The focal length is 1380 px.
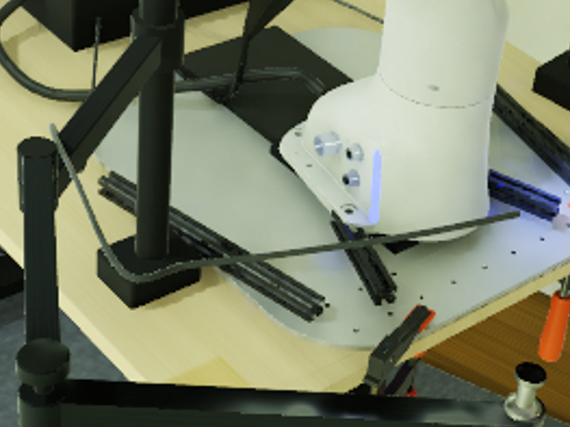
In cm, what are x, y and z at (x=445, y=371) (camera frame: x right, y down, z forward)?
(29.0, 28.6, 248.3)

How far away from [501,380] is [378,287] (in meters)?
1.30

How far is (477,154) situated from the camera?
4.195ft

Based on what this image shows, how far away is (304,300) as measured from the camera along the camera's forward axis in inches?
47.59

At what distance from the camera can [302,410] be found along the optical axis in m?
0.71

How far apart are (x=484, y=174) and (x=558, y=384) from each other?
1.25 metres

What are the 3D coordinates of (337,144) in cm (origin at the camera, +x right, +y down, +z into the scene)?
(5.0, -6.6, 132.1)

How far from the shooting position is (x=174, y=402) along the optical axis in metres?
0.71

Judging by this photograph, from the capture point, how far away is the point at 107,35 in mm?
1563

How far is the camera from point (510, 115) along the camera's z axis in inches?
58.40

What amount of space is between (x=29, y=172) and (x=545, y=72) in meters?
0.81

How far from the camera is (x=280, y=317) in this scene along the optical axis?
1.22 metres

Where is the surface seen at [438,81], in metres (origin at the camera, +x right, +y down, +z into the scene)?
(0.135, -0.116, 1.209)

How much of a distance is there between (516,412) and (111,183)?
0.69 meters

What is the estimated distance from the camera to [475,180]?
4.246 feet

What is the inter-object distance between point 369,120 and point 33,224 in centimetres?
49.6

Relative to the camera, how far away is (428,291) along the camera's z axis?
4.141ft
